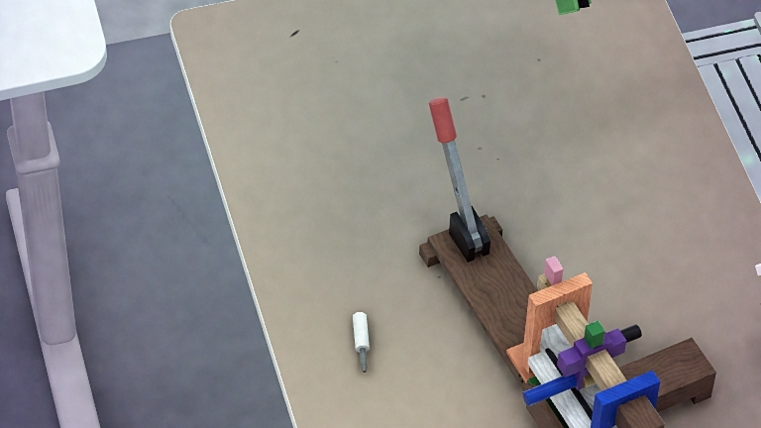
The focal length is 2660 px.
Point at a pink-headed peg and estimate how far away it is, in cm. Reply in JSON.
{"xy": [555, 271], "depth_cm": 277.6}
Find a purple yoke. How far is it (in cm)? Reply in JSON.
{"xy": [581, 351], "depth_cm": 274.8}
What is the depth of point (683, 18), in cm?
448.7
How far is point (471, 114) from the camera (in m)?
3.161
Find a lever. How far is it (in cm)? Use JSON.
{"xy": [447, 124], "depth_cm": 293.5}
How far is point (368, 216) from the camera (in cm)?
306.2
